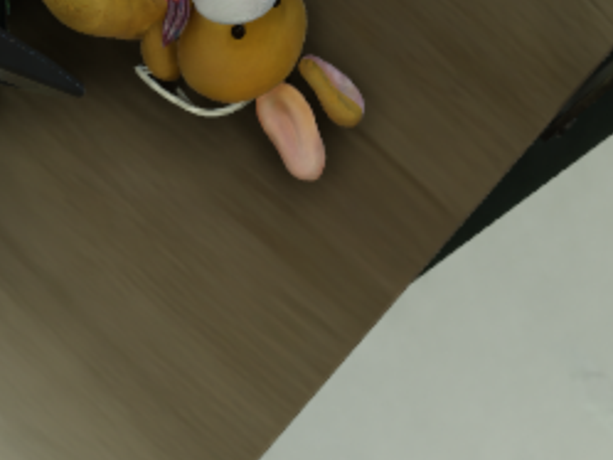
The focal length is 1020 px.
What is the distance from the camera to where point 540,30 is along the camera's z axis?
0.942 feet

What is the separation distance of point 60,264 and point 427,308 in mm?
767

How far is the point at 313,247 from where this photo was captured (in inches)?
10.71

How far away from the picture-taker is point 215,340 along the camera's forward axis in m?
0.27

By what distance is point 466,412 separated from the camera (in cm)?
100.3

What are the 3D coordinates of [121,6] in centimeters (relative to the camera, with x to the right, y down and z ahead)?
(-4.3, -5.2, 24.0)

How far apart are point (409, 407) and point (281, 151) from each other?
0.76 meters

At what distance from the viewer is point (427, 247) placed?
277mm

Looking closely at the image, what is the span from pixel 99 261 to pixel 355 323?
0.228 ft

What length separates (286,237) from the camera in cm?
27.1

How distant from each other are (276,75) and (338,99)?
0.73 inches

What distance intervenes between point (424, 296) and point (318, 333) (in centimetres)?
74.2

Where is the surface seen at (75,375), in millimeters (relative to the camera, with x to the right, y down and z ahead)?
(-60, 37, 259)

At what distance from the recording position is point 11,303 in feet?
0.84

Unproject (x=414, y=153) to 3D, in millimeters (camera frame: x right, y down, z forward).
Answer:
(29, -21, 279)

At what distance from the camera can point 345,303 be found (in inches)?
10.72

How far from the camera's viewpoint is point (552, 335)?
1.02m
